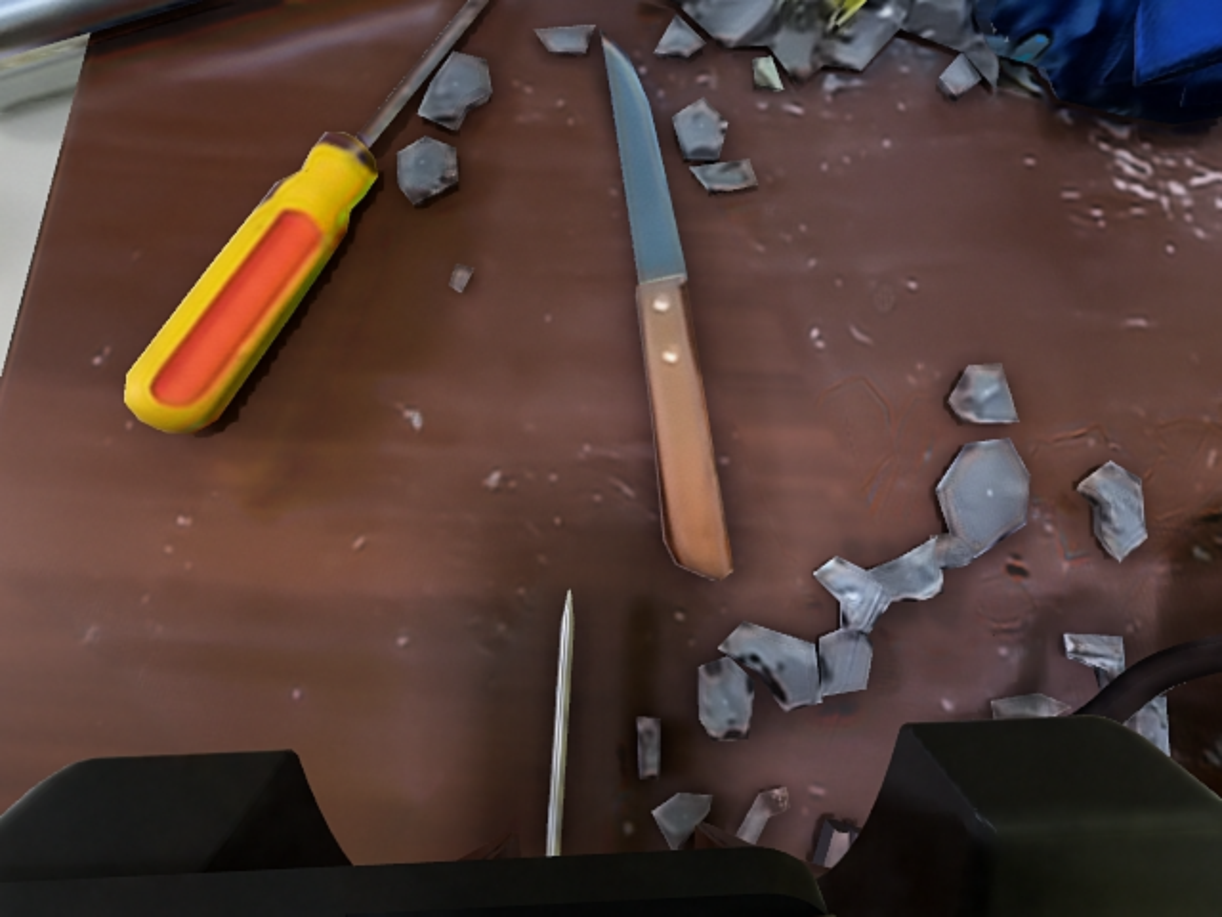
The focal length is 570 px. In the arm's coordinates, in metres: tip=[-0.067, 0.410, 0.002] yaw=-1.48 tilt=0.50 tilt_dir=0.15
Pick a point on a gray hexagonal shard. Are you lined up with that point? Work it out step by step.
Gray hexagonal shard: at (995, 490)
Going straight down, the gripper lands at: (610, 771)
Offset right in the picture ~ 0.140 m
Offset up in the picture ~ 0.089 m
Picture right, in the arm's axes = (cos(yaw), sin(yaw)) = (cos(-1.48), sin(-1.48)) = (0.091, -0.996)
Picture up, in the arm's axes = (-sin(yaw), cos(yaw)) = (0.996, 0.091)
Move = offset right * picture right + offset up * picture up = 0.140 * (0.091, -0.996) + 0.089 * (0.996, 0.091) = (0.101, -0.131) m
Target = tip + move = (-0.067, 0.410) + (0.101, -0.131) = (0.034, 0.279) m
Distance to move = sqrt(0.101**2 + (-0.131)**2) = 0.165 m
Lined up (within 0.02 m)? 0.165 >= 0.02, so no
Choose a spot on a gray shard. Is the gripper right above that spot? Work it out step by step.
Gray shard: at (976, 404)
Going straight down, the gripper lands at: (610, 771)
Offset right in the picture ~ 0.137 m
Offset up in the picture ~ 0.120 m
Picture right, in the arm's axes = (cos(yaw), sin(yaw)) = (cos(-1.48), sin(-1.48)) = (0.091, -0.996)
Picture up, in the arm's axes = (-sin(yaw), cos(yaw)) = (0.996, 0.091)
Move = offset right * picture right + offset up * picture up = 0.137 * (0.091, -0.996) + 0.120 * (0.996, 0.091) = (0.132, -0.126) m
Target = tip + move = (-0.067, 0.410) + (0.132, -0.126) = (0.065, 0.284) m
Distance to move = sqrt(0.132**2 + (-0.126)**2) = 0.182 m
Lined up (within 0.02 m)? 0.182 >= 0.02, so no
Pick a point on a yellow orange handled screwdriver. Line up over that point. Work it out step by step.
Yellow orange handled screwdriver: at (212, 325)
Going straight down, the gripper lands at: (610, 771)
Offset right in the picture ~ -0.133 m
Offset up in the picture ~ 0.155 m
Picture right, in the arm's axes = (cos(yaw), sin(yaw)) = (cos(-1.48), sin(-1.48)) = (0.091, -0.996)
Picture up, in the arm's axes = (-sin(yaw), cos(yaw)) = (0.996, 0.091)
Move = offset right * picture right + offset up * picture up = -0.133 * (0.091, -0.996) + 0.155 * (0.996, 0.091) = (0.142, 0.147) m
Target = tip + move = (-0.067, 0.410) + (0.142, 0.147) = (0.075, 0.557) m
Distance to move = sqrt(0.142**2 + 0.147**2) = 0.204 m
Lined up before moving (within 0.02 m)? 0.204 >= 0.02, so no
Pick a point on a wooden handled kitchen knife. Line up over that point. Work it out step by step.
Wooden handled kitchen knife: at (661, 281)
Going straight down, the gripper lands at: (610, 771)
Offset right in the picture ~ 0.026 m
Offset up in the picture ~ 0.173 m
Picture right, in the arm's axes = (cos(yaw), sin(yaw)) = (cos(-1.48), sin(-1.48)) = (0.091, -0.996)
Picture up, in the arm's axes = (-sin(yaw), cos(yaw)) = (0.996, 0.091)
Move = offset right * picture right + offset up * picture up = 0.026 * (0.091, -0.996) + 0.173 * (0.996, 0.091) = (0.175, -0.010) m
Target = tip + move = (-0.067, 0.410) + (0.175, -0.010) = (0.108, 0.400) m
Distance to move = sqrt(0.175**2 + (-0.010)**2) = 0.175 m
Lined up before moving (within 0.02 m)? 0.175 >= 0.02, so no
